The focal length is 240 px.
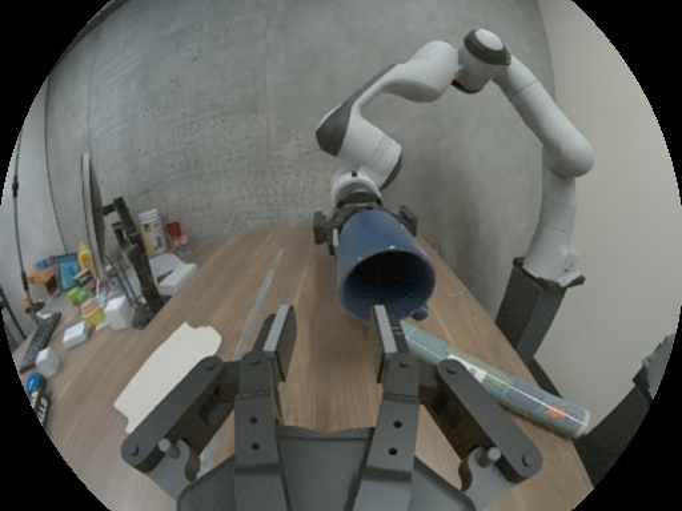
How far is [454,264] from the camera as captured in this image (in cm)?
106.7

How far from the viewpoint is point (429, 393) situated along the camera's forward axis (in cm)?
7.8

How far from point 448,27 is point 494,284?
1.317 metres

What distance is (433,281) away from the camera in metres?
0.189

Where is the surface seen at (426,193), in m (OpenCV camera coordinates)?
(0.360, -0.259, 0.927)

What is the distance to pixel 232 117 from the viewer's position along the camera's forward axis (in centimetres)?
77.7

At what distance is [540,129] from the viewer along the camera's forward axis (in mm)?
367

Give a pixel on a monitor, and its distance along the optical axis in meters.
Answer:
[91,221], 0.402 meters

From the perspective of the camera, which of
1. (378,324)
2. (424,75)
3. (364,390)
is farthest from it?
(424,75)

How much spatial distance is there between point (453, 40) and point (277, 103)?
0.807 metres

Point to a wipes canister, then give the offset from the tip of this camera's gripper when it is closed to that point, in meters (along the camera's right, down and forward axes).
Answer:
(147, 222), offset (-0.899, -0.189, 0.717)

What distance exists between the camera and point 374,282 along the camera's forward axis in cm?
25.9

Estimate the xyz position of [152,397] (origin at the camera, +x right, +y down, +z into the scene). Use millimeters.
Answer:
(-291, 219, 237)

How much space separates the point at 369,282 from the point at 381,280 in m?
0.014

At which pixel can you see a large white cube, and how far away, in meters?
(119,309), 0.419 meters

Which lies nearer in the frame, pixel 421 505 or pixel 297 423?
pixel 421 505

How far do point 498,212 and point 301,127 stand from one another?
0.967 meters

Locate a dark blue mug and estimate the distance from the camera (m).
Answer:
(362, 276), 0.265 m

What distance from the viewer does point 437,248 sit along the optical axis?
3.382 feet

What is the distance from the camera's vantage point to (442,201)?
37.05 inches

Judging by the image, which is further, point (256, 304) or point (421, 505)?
point (256, 304)
